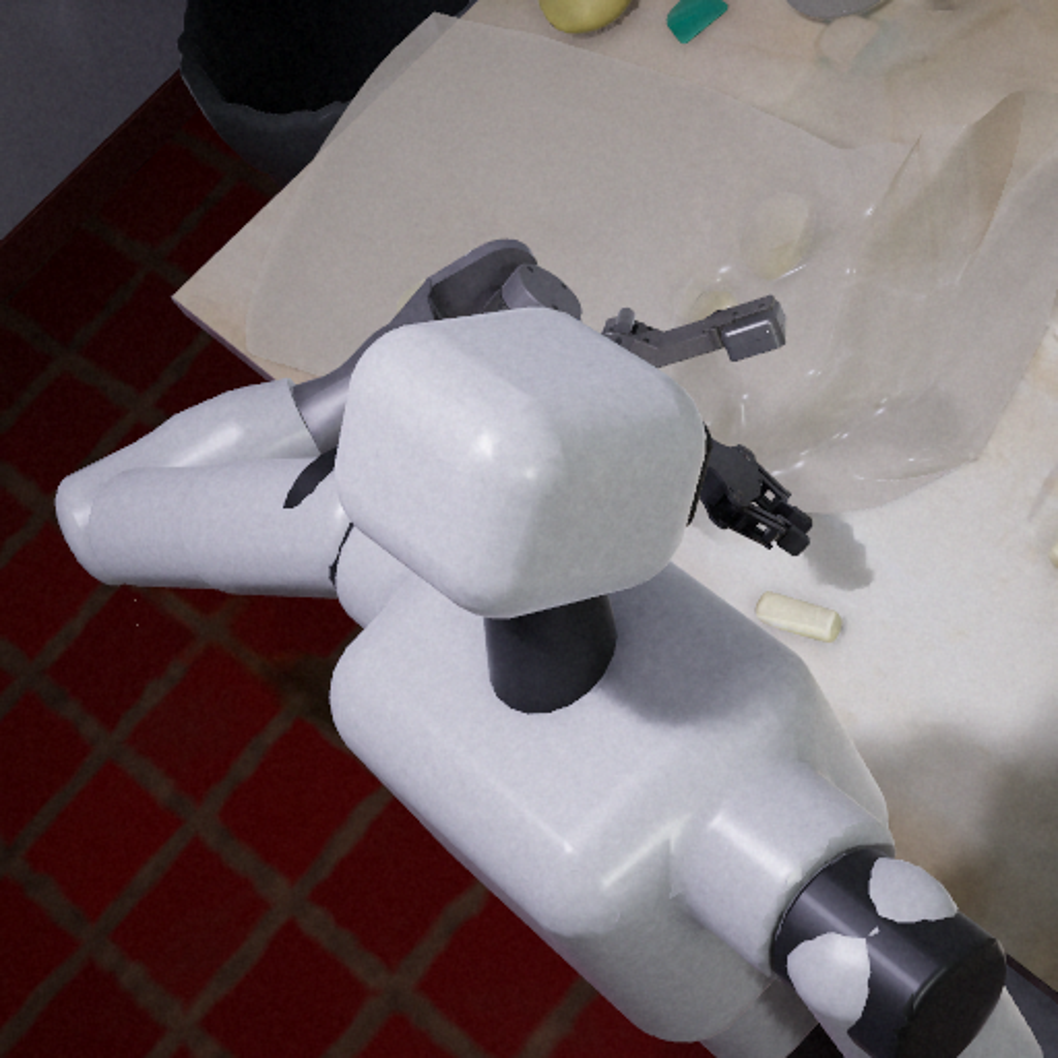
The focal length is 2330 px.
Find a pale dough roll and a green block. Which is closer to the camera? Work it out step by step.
Pale dough roll: at (806, 618), depth ≈ 176.1 cm
Green block: at (697, 11), depth ≈ 217.0 cm
Depths: 176.1 < 217.0
Answer: pale dough roll
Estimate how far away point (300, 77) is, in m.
2.818
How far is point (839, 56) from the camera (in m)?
2.077
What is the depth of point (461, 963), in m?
2.712
